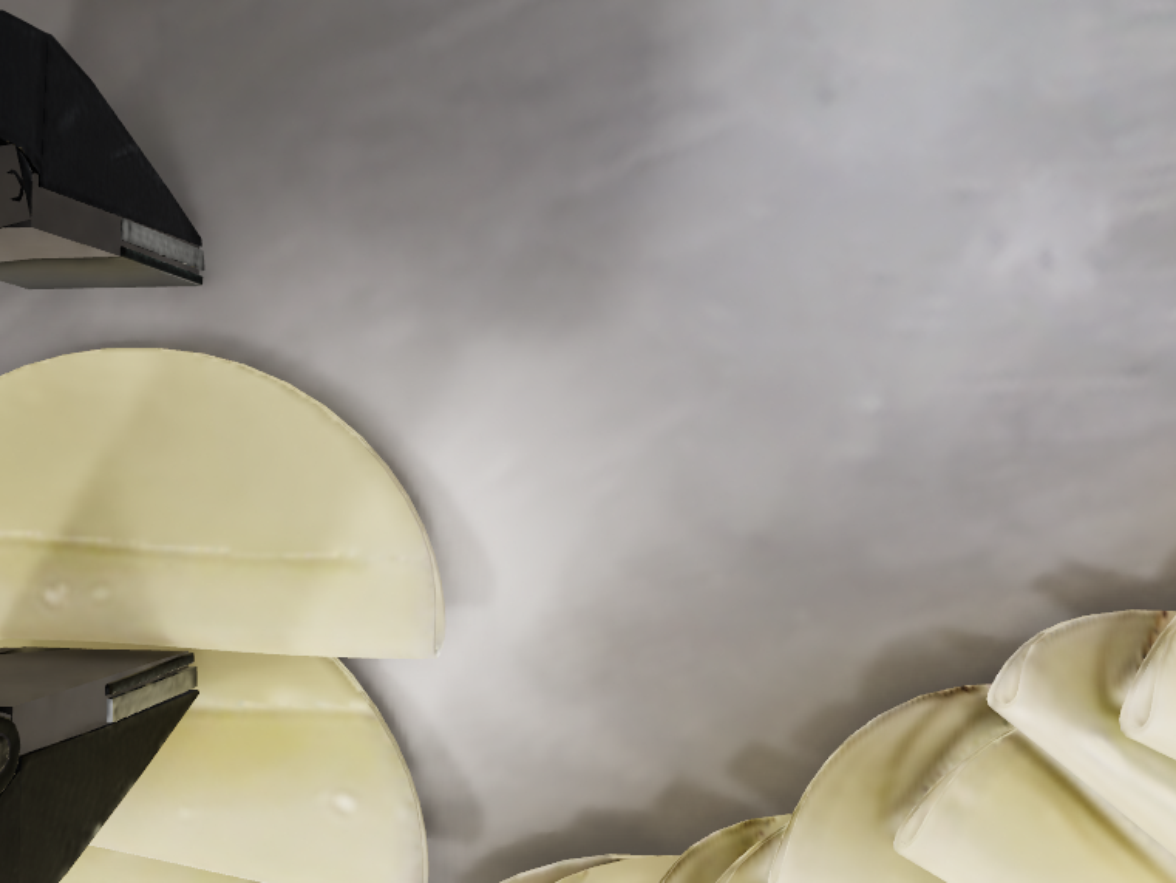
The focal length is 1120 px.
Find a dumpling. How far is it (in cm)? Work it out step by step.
Position in the image: (90, 481)
Edges: (145, 644), (154, 347)
Span in the image = √((154 − 145)² + (644 − 347)²) = 297 px
Actual span ≈ 4.1 cm
Distance = focal length × actual span ÷ span in the image = 1120 × 4.1 ÷ 297 = 15.5 cm
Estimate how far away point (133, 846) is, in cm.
15.4
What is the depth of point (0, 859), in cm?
11.5
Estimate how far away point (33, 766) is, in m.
0.12
